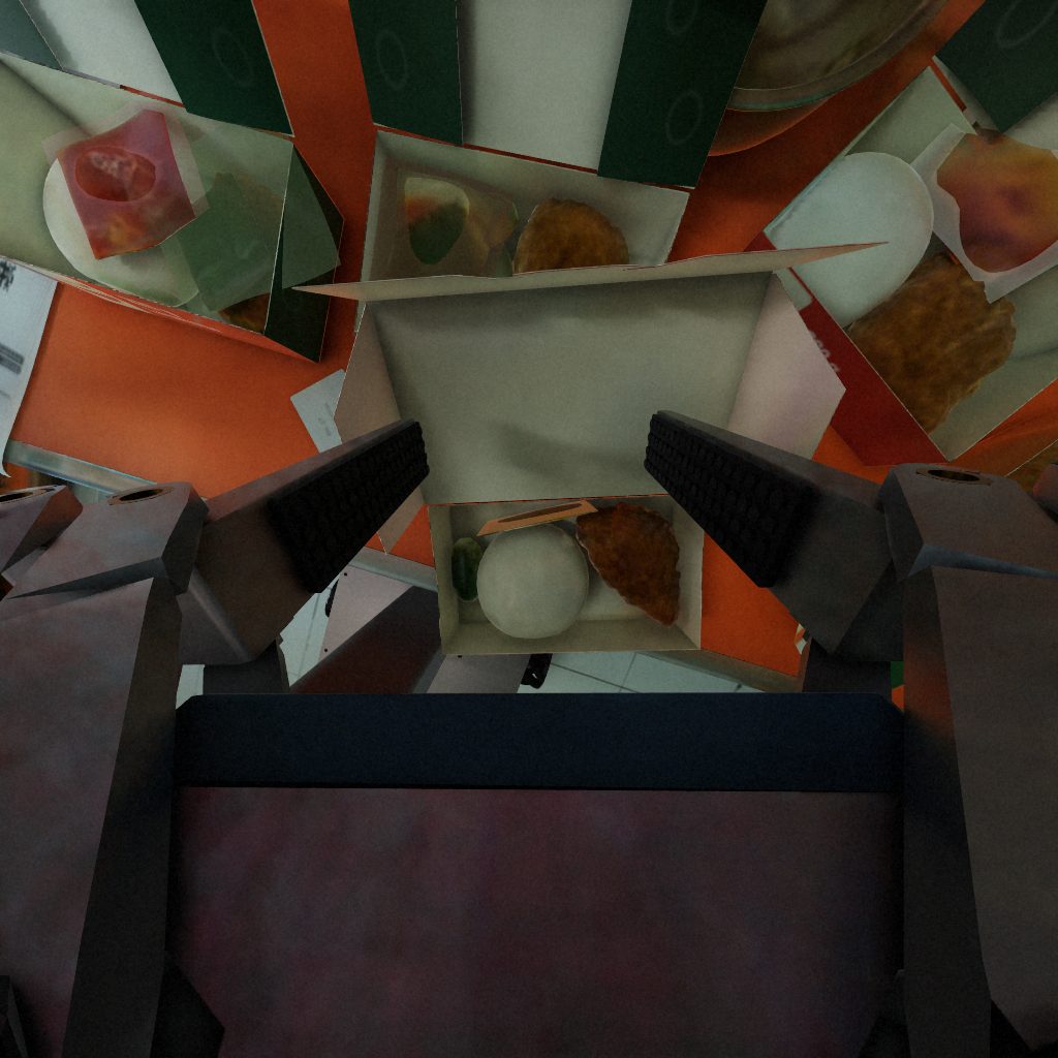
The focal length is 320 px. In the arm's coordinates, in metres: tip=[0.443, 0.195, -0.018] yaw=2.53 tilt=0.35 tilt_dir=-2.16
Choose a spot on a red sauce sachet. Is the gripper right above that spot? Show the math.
Red sauce sachet: at (119, 195)
Spot straight below the gripper: (536, 450)
Offset right in the picture ≈ -0.243 m
Offset up in the picture ≈ 0.155 m
Picture right, in the arm's axes = (cos(yaw), sin(yaw)) = (cos(2.53), sin(2.53)) = (-0.819, 0.574)
Picture up, in the arm's axes = (-sin(yaw), cos(yaw)) = (-0.574, -0.819)
Move = offset right * picture right + offset up * picture up = -0.243 * (-0.819, 0.574) + 0.155 * (-0.574, -0.819) = (0.110, -0.266) m
Goal = tip + move = (0.443, 0.195) + (0.110, -0.266) = (0.553, -0.071) m
Length of the move = sqrt(0.110^2 + (-0.266)^2) = 0.288 m
Lined up (within 0.02 m)? 0.288 >= 0.02, so no
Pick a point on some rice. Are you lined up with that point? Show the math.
Rice: at (523, 580)
Spot straight below the gripper: (536, 450)
Offset right in the picture ≈ -0.012 m
Offset up in the picture ≈ -0.084 m
Picture right, in the arm's axes = (cos(yaw), sin(yaw)) = (cos(2.53), sin(2.53)) = (-0.819, 0.574)
Picture up, in the arm's axes = (-sin(yaw), cos(yaw)) = (-0.574, -0.819)
Move = offset right * picture right + offset up * picture up = -0.012 * (-0.819, 0.574) + (-0.084) * (-0.574, -0.819) = (0.058, 0.062) m
Goal = tip + move = (0.443, 0.195) + (0.058, 0.062) = (0.501, 0.257) m
Length of the move = sqrt(0.058^2 + 0.062^2) = 0.085 m
Lined up (within 0.02 m)? 0.085 >= 0.02, so no
